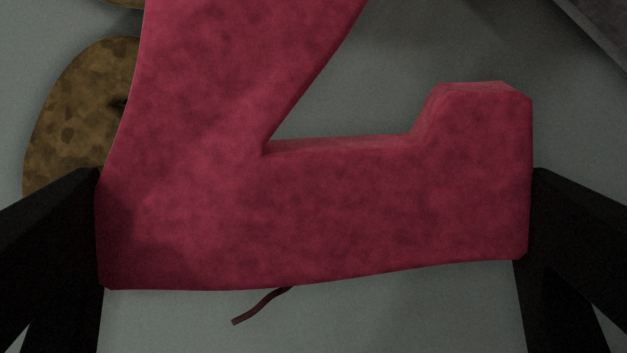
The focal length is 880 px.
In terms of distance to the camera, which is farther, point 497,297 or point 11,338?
point 497,297

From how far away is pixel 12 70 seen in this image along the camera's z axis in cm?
16.9

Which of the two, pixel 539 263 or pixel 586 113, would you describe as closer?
pixel 539 263

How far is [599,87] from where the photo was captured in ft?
0.51

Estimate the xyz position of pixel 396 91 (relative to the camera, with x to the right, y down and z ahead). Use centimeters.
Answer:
(1.5, -1.5, 16.0)

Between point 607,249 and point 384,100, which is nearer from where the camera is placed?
point 607,249

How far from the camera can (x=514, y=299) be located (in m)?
0.16

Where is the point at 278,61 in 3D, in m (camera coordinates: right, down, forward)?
(-0.004, -0.014, 0.111)

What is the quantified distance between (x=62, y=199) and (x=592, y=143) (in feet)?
0.32

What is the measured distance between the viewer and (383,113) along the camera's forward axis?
16.1cm

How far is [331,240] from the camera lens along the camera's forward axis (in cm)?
11.8

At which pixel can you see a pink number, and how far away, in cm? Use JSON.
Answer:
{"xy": [234, 215], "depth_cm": 11.6}

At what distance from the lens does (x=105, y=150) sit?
159 mm

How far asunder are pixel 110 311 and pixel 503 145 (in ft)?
0.30

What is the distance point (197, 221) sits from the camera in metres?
0.12

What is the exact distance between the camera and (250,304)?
0.17 metres
